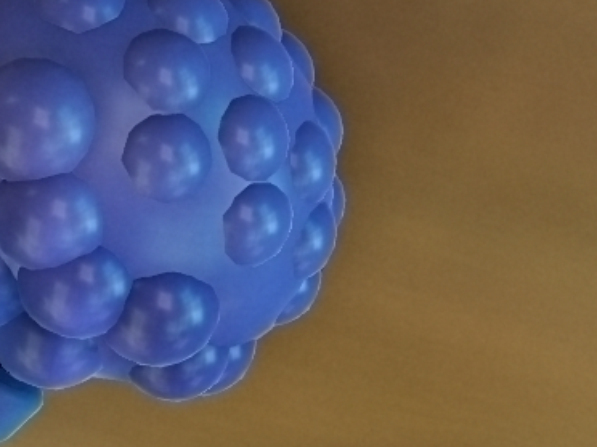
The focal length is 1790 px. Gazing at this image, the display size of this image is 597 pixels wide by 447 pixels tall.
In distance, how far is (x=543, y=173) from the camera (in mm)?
240

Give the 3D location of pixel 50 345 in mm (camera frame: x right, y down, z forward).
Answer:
(-28, 14, 204)

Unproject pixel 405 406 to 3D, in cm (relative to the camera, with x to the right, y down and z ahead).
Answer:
(1.5, 2.6, 25.8)

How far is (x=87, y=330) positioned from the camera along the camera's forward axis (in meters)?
0.201

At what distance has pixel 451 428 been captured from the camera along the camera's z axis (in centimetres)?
26.0

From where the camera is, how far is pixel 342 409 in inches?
10.22

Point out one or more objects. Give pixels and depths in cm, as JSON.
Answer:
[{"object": "purple toy berry", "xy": [82, 95], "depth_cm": 19.5}]

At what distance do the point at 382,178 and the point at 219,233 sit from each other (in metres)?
0.046

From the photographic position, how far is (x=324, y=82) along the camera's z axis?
9.31 inches

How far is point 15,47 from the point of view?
0.199 metres

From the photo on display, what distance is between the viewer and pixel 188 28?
0.201 metres

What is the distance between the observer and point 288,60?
207 mm
